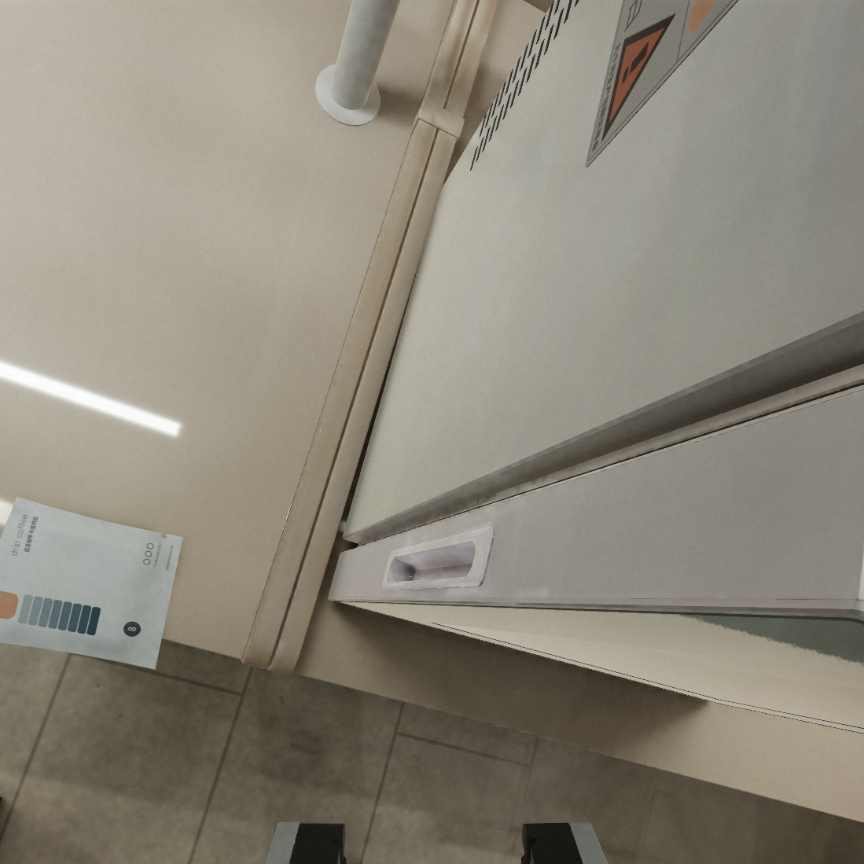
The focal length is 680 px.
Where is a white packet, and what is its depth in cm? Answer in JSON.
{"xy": [77, 593], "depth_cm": 47.4}
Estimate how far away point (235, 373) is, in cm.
53.5
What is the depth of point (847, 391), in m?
0.125
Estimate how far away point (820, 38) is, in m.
0.150
